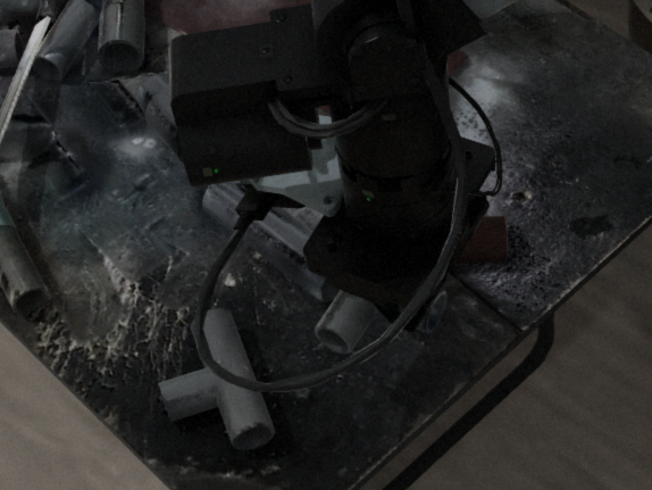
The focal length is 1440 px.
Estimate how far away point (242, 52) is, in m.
0.650
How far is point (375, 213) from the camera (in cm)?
71.6
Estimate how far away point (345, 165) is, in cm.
69.9
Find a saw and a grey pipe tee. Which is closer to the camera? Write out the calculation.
Saw: pixel (15, 89), depth ≈ 99.3 cm
Grey pipe tee: pixel (259, 426), depth ≈ 84.3 cm
Depths: 84.3 < 99.3
Answer: grey pipe tee
